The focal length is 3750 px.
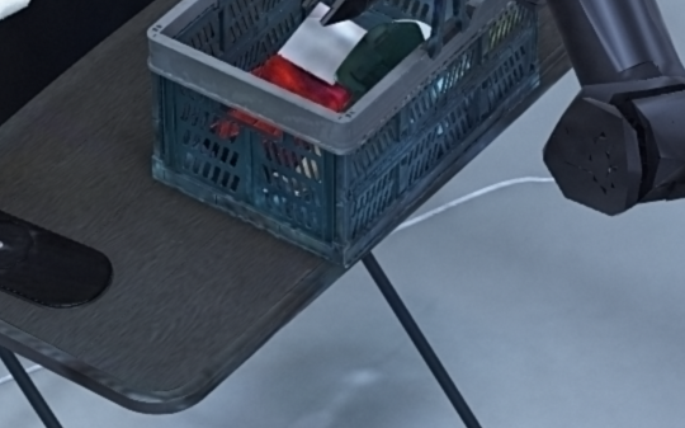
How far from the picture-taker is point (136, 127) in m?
3.165

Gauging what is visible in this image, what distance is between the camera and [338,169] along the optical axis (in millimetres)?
2968

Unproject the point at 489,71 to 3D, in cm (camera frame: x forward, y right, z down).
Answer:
(312.3, 12.2, -11.8)

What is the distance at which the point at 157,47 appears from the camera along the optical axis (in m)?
3.016

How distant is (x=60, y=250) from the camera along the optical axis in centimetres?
303.7

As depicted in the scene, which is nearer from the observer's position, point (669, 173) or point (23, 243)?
point (669, 173)

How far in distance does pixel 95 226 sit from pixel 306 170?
17.9cm

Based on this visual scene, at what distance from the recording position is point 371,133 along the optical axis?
116.85 inches

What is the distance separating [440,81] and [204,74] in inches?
11.25

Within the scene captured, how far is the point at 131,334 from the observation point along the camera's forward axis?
2.969 meters

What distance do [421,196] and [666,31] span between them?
41.1 centimetres

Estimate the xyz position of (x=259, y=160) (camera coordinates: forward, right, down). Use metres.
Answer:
(3.029, -0.067, -0.043)

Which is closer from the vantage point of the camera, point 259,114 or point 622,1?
point 622,1

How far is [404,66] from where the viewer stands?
2986mm

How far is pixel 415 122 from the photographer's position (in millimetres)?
3052

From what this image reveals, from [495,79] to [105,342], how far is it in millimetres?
458

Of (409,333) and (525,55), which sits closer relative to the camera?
(525,55)
